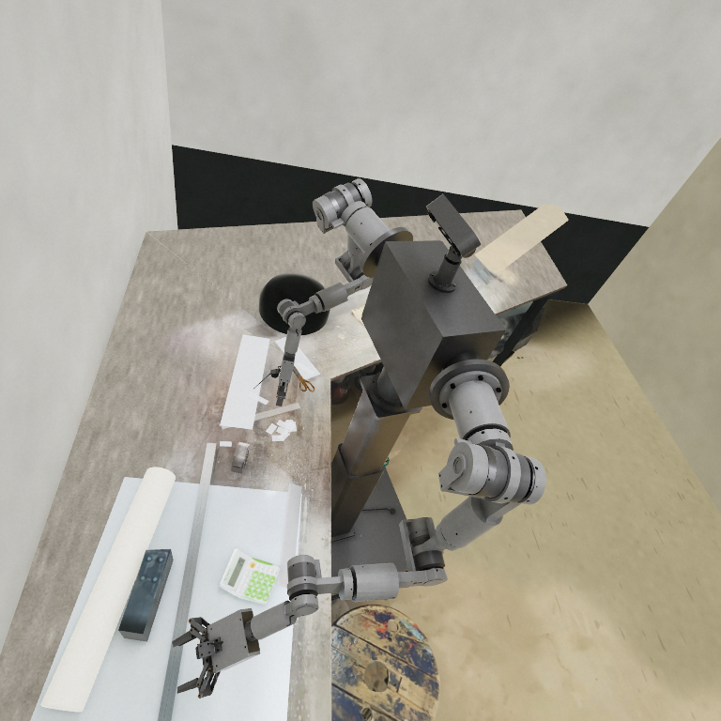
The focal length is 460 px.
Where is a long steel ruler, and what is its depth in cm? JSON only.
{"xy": [181, 615], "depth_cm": 124.5}
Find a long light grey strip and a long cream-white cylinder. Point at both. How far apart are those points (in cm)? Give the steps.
Long light grey strip: pixel (288, 552), depth ≈ 141.8 cm
Long cream-white cylinder: pixel (143, 522), depth ≈ 130.0 cm
Gap in the image plane ≈ 41.9 cm
Depth gap = 141.8 − 130.0 = 11.8 cm
Total distance = √(gap in the image plane² + depth gap²) = √(41.9² + 11.8²) = 43.5 cm
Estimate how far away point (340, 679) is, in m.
1.43
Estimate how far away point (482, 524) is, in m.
0.88
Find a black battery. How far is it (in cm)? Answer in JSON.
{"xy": [155, 575], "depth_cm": 121.2}
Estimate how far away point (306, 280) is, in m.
2.10
